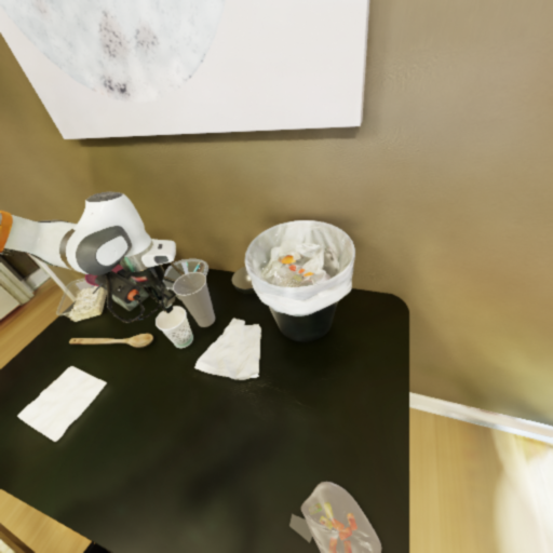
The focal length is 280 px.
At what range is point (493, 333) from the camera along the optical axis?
907 mm

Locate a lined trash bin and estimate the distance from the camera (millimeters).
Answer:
(336, 240), 764 millimeters

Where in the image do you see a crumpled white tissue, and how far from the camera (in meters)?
(235,342), 0.857 meters

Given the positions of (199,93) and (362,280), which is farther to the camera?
(362,280)

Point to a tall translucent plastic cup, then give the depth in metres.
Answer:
[193, 287], 0.901 metres

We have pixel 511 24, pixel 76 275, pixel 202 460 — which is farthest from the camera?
pixel 76 275

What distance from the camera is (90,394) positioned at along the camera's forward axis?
2.607ft

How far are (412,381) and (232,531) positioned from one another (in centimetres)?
96.0

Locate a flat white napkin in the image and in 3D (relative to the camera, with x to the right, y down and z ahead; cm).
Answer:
[57, 416], at (-58.6, 37.5, 76.0)

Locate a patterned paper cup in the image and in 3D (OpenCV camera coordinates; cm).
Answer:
(180, 334), at (-28.0, 16.9, 83.0)

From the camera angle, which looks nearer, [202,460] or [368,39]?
[368,39]

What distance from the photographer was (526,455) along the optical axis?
113.7cm

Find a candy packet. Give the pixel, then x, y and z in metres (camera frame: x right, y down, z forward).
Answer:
(329,508), at (0.101, 0.437, 0.535)

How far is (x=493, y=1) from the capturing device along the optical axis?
1.493 feet

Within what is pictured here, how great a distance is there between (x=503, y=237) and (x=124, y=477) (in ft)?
3.457

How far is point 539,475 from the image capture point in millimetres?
1086

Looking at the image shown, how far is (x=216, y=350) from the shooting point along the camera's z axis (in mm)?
849

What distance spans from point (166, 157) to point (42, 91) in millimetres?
366

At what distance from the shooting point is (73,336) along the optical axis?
3.195 feet

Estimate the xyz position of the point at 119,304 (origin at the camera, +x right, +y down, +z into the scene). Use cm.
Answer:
(-58.7, 10.3, 106.0)

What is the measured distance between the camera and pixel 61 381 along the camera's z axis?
83.7 centimetres

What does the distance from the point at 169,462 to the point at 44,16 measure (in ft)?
3.496

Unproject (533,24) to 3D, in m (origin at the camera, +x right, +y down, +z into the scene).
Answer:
(0.414, -0.407, 0.457)
